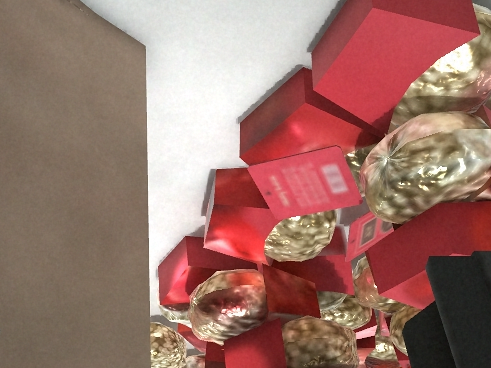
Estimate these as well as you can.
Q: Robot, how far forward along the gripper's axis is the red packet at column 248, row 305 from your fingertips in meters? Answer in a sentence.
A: It's 0.198 m.
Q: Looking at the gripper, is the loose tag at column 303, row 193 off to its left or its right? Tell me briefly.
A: Right, judging by the image.
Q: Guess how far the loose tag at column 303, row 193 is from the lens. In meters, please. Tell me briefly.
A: Approximately 0.405 m.
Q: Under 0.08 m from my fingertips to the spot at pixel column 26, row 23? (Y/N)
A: N
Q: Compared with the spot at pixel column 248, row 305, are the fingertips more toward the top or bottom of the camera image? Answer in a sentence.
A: The fingertips are closer to the top edge than the spot at pixel column 248, row 305.
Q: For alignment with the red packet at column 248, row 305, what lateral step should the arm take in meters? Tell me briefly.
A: For the red packet at column 248, row 305: 0.034 m right.
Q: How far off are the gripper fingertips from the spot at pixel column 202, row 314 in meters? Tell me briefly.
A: 0.354 m, roughly.
